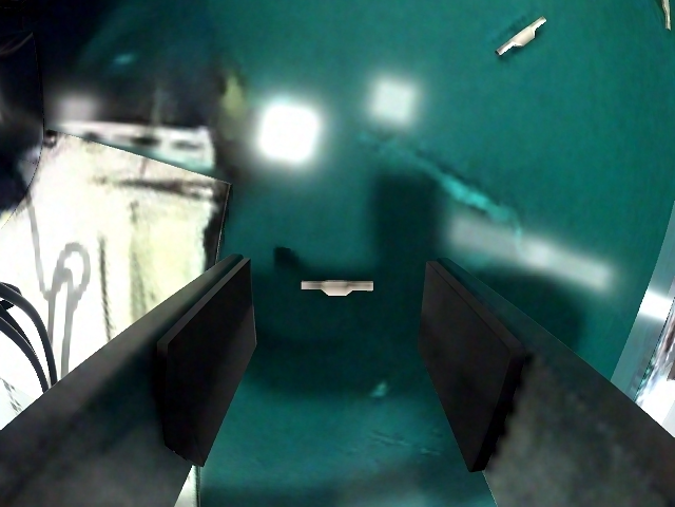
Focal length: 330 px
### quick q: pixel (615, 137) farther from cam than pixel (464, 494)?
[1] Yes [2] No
2

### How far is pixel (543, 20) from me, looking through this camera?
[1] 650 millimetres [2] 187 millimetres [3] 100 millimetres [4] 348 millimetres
3

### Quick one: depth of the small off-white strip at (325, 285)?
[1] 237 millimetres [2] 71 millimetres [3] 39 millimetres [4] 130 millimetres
4

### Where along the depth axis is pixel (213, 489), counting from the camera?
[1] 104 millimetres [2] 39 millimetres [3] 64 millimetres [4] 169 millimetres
4

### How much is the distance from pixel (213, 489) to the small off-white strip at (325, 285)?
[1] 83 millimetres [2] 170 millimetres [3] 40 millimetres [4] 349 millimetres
2

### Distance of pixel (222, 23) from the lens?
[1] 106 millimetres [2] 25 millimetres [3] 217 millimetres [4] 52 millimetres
1

